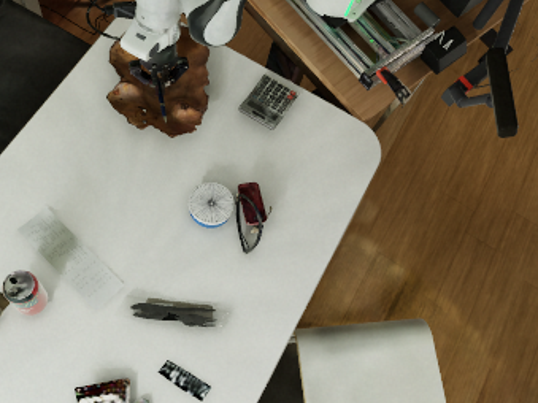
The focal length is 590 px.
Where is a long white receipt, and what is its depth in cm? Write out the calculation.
Pixel: (64, 248)
Opposite edges: (32, 218), (110, 298)
Size in the image = √((110 − 32)² + (298 − 218)²) = 112 px
Physical size ≈ 24.6 cm
Distance from the camera = focal length × physical size / size in the image = 590 × 24.6 / 112 = 129.6 cm
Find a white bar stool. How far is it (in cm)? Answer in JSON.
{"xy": [391, 402], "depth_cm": 145.7}
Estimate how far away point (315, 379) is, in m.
1.444
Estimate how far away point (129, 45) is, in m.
1.160
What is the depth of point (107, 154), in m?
1.358
